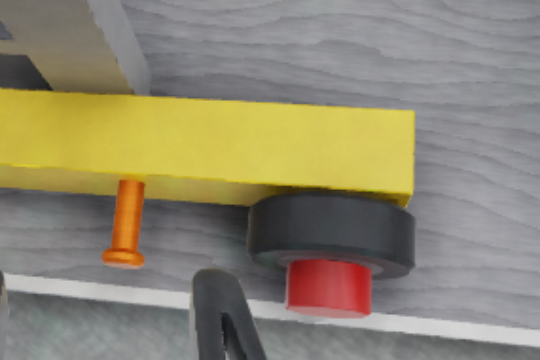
Check whether the end effector's approach axis comes within 2 cm of the wheel at (x=336, y=245).
Answer: Nope
How much lateral travel brings the tool tip in line with the point at (x=35, y=198), in centimetres?
Answer: Left: 2 cm
Give the along-axis distance from the fingertip plane to the wheel at (x=336, y=245). Give it in centimetres.
Answer: Approx. 3 cm
if the hand moves 11 cm straight ahead, does it still fall short of the point at (x=35, y=198)
Answer: Nope
